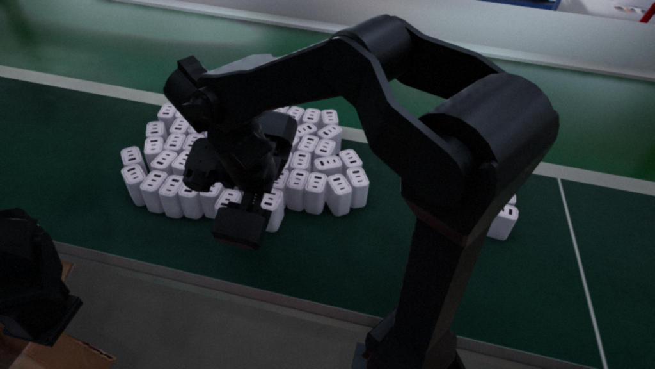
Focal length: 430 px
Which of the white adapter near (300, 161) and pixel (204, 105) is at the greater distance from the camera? The white adapter near (300, 161).
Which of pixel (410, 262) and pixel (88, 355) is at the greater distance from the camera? Pixel (88, 355).
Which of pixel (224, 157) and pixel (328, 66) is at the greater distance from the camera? Pixel (224, 157).
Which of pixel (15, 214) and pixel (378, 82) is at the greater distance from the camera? Pixel (15, 214).
